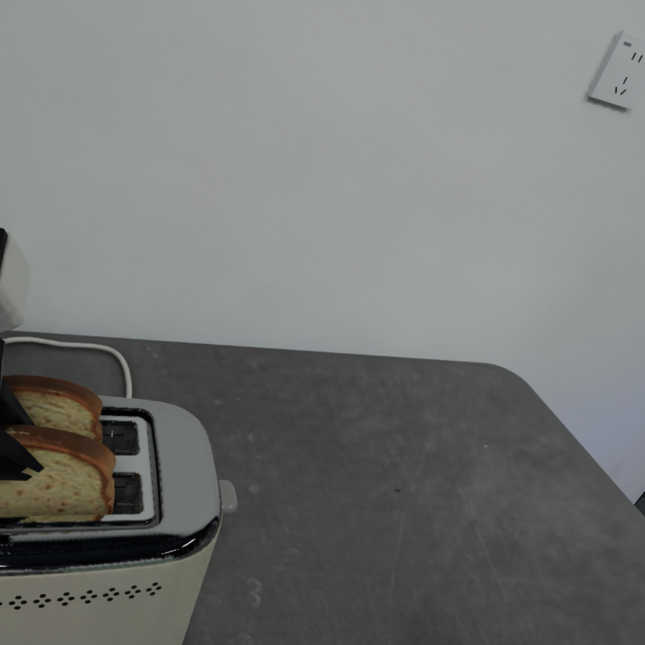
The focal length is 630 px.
Operator: For the log: distance between the white power cord @ (10, 339) and the spot at pixel (125, 65)? Measure in metres. Round it.
Robot: 0.35
Operator: Check if the white power cord @ (10, 339) is closer to camera than the spot at pixel (419, 335). Write 1 for yes and 0 for no.
Robot: 1
Operator: Can you estimate how far the spot at pixel (419, 335) is from the spot at pixel (447, 217)? Measure in metres. Round it.
Robot: 0.21
